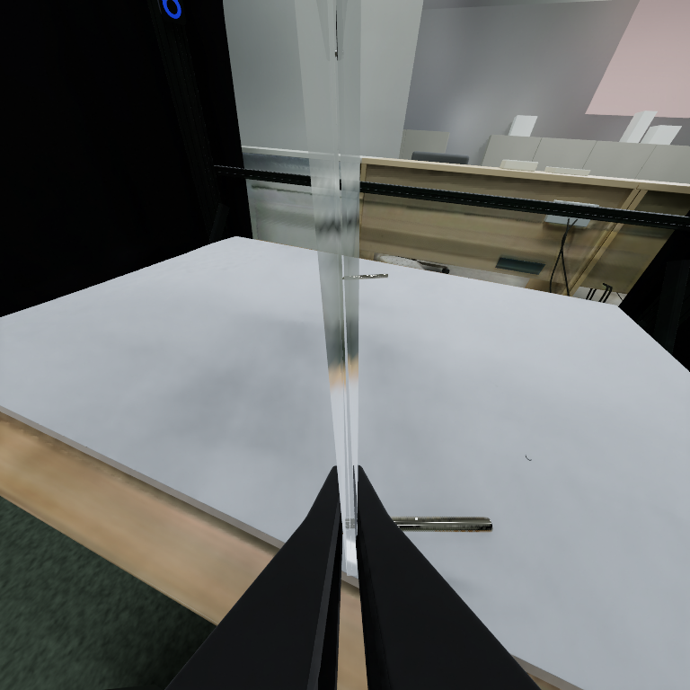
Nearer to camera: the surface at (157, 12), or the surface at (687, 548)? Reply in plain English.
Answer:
Looking at the surface at (157, 12) and the surface at (687, 548), the camera sits closer to the surface at (687, 548).
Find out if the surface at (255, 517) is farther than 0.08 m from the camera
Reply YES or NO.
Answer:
YES
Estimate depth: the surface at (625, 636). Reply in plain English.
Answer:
In this image, the depth of the surface at (625, 636) is roughly 0.127 m.
